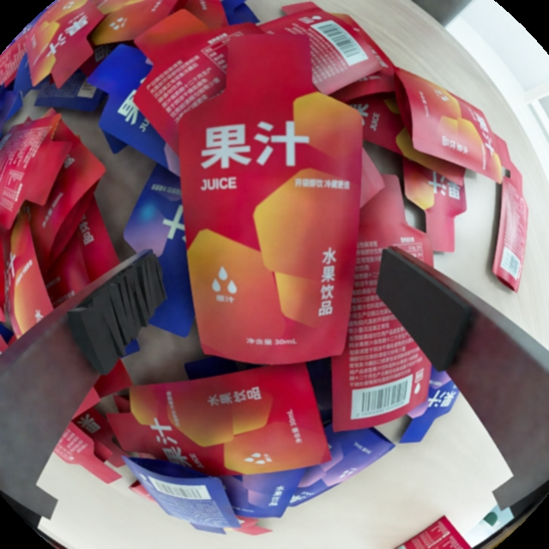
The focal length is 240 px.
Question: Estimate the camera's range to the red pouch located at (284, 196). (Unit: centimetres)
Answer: Approx. 8 centimetres.

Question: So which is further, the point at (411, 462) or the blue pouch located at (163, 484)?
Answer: The point at (411, 462).

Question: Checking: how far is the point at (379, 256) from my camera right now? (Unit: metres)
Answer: Approx. 0.11 metres.

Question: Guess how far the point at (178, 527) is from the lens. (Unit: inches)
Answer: Approx. 6 inches.

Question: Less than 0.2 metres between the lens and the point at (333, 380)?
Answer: Yep.

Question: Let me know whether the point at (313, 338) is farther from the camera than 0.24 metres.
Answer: Nope.

